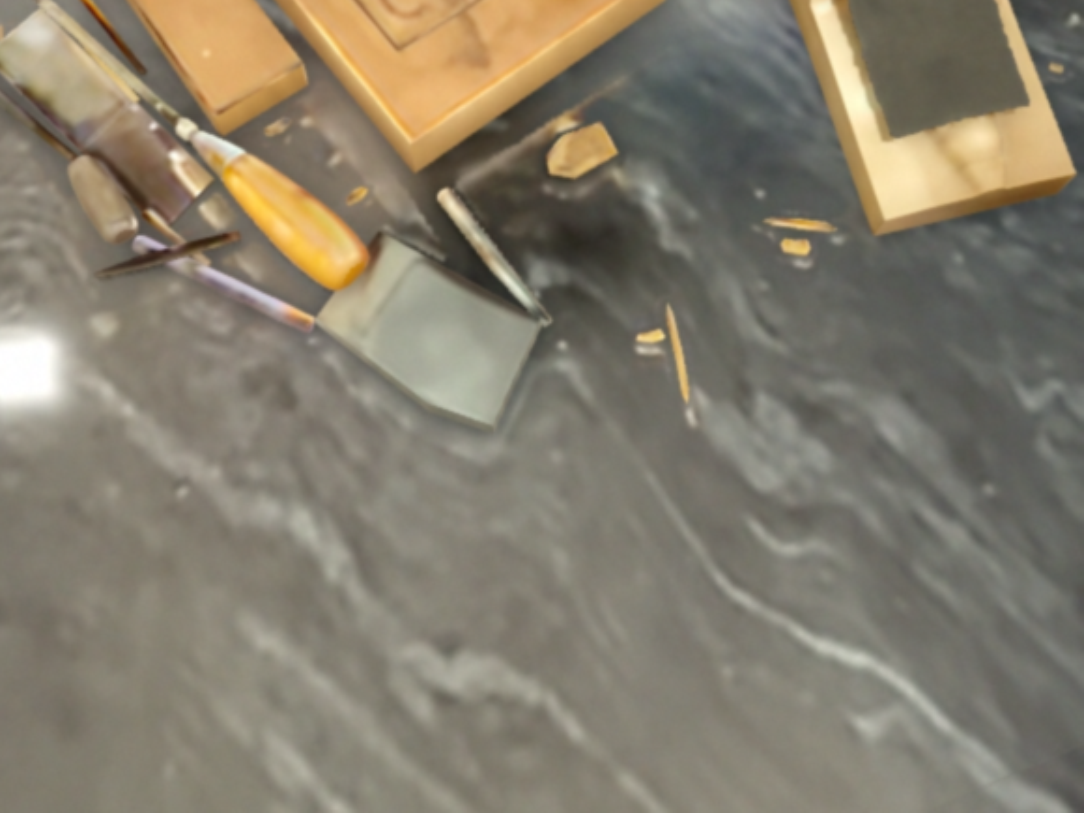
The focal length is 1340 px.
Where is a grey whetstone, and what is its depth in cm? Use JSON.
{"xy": [449, 337], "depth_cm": 66.2}
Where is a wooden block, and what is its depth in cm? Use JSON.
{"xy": [228, 45], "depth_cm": 70.1}
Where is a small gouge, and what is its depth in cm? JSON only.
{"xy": [92, 185], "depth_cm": 67.7}
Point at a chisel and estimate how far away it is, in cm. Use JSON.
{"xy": [324, 262], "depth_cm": 65.6}
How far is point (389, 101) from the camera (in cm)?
67.6
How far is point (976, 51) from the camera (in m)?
0.68
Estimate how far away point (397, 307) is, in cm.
66.7
